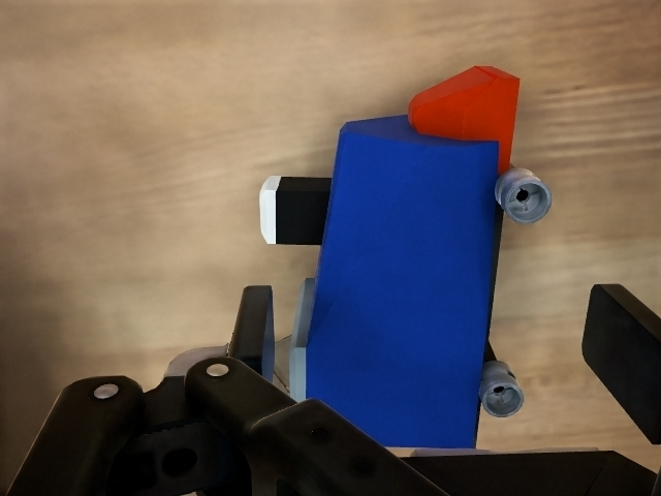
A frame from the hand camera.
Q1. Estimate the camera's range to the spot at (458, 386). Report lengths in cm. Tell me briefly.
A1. Roughly 17.4 cm from the viewpoint.

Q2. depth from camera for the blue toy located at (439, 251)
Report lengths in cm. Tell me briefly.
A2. 16.0 cm, roughly.

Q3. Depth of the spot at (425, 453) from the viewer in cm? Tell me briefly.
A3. 9.7 cm, roughly.

